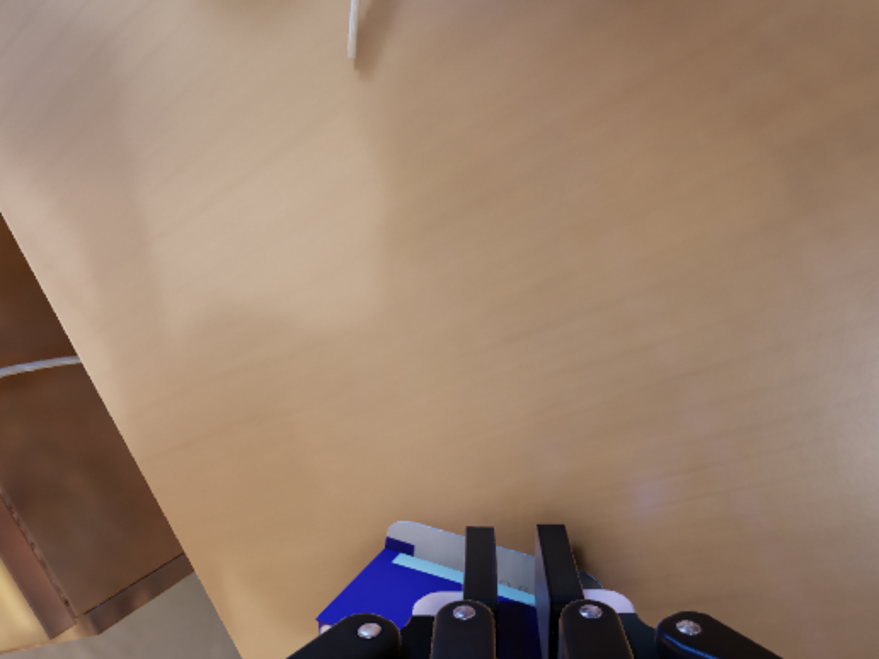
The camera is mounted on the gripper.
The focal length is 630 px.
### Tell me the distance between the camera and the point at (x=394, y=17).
About 14.6 cm.

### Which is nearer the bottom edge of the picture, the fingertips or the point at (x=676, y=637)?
The point at (x=676, y=637).

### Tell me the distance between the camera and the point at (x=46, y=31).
About 18.7 cm.

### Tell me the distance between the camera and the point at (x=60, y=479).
About 44.6 cm.

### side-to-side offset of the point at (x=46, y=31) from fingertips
13.9 cm left.

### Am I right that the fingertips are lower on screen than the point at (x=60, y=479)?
Yes.

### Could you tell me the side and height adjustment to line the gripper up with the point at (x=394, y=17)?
3.0 cm left, 13.5 cm up.

